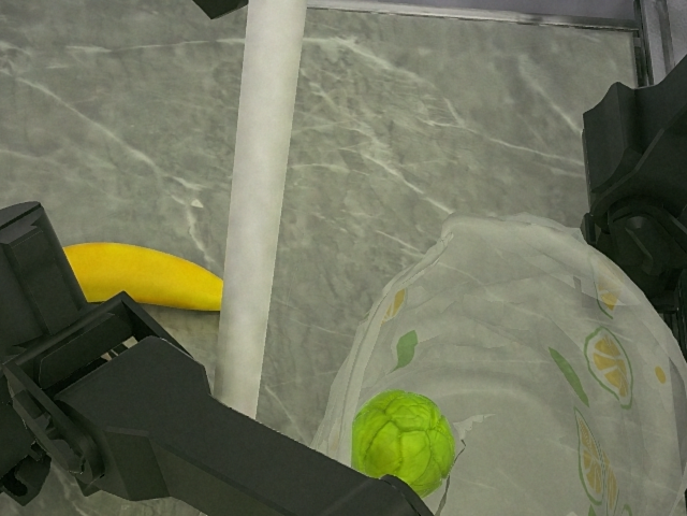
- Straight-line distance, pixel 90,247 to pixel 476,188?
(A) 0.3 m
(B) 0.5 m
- (A) 0.3 m
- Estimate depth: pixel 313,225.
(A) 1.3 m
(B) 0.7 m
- (A) 1.3 m
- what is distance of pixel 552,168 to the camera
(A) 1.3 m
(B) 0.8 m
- (A) 1.3 m
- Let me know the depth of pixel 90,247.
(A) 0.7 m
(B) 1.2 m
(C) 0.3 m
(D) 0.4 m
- (B) 1.2 m
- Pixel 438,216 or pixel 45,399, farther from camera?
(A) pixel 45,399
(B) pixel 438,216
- (B) pixel 438,216
